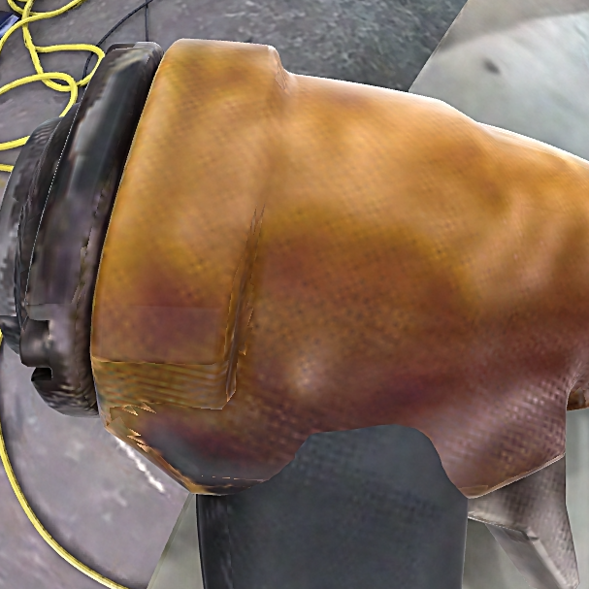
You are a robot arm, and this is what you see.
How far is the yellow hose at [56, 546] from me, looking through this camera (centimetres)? 49.1
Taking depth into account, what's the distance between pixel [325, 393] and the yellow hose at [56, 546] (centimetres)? 60.8
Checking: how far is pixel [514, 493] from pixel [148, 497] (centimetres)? 57.2
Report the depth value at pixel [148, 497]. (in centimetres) 54.7
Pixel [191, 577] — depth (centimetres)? 8.5
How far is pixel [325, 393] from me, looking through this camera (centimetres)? 6.1
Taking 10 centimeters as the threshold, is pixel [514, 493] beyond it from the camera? No
